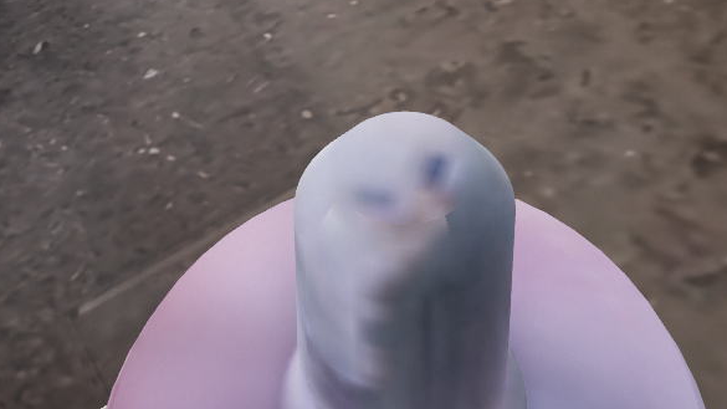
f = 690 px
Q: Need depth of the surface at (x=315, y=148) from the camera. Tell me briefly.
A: About 14.0 inches.
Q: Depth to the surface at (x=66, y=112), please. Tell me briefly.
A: It's 15.2 inches away.
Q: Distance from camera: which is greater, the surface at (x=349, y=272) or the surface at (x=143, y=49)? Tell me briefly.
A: The surface at (x=143, y=49) lies farther out.
